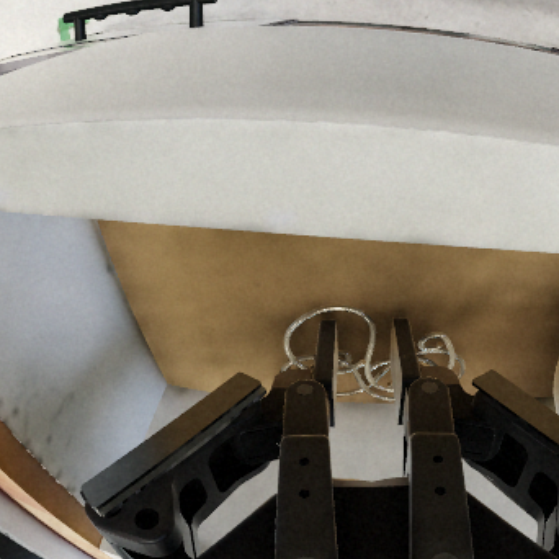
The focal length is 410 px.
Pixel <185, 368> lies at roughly 197mm from the camera.
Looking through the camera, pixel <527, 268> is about 128mm away.
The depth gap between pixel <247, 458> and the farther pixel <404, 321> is 30mm.
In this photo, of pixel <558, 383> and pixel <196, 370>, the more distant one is pixel <196, 370>.
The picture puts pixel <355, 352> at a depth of 169mm.
